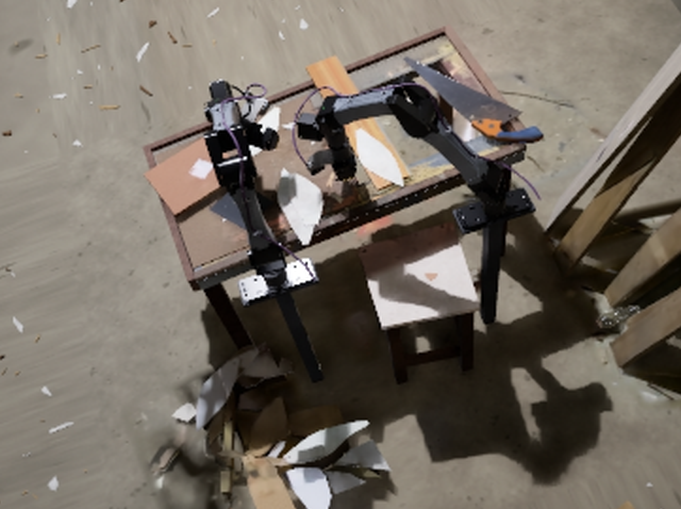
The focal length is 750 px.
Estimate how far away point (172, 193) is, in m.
2.195
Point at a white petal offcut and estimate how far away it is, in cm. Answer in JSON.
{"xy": [306, 487], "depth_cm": 227.6}
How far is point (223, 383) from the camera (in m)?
2.484
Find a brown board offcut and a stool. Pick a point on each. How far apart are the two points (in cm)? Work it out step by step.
Brown board offcut: at (270, 485), depth ≈ 229.2 cm
Stool: at (404, 270), depth ≈ 219.8 cm
Offset across the image ≈ 76.7 cm
Depth offset = 229.2 − 219.8 = 9.4 cm
Total distance = √(offset across the image² + depth offset²) = √(76.7² + 9.4²) = 77.3 cm
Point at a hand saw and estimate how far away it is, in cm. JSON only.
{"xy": [483, 106], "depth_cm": 222.4}
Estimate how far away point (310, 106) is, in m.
2.330
